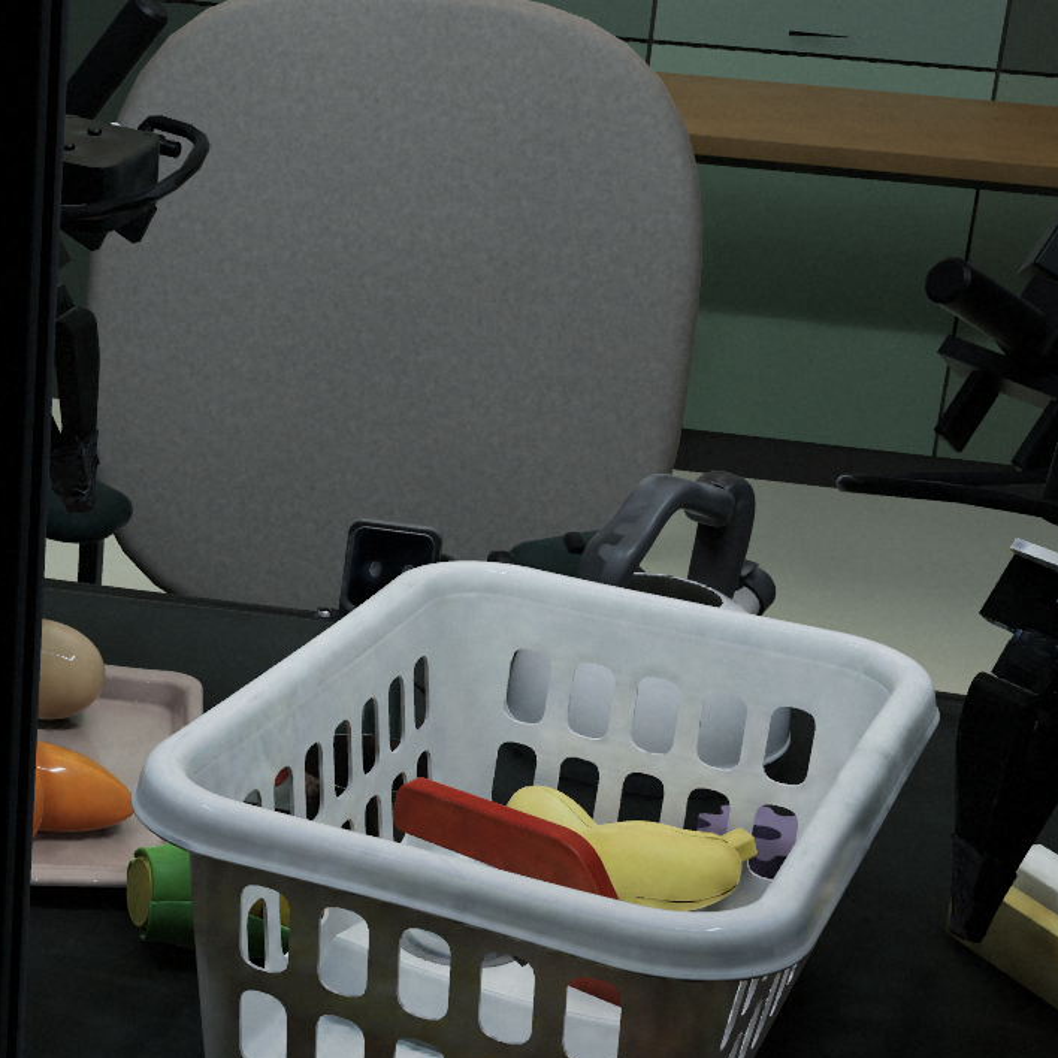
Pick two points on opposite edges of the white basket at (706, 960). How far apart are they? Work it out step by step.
Real span ≈ 22.6 cm
Opposite edges: (137, 818), (886, 818)
Span in the image = 886 − 137 = 749 px
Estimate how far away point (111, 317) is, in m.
1.82
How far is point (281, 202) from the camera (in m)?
1.78
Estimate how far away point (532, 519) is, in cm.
178.1
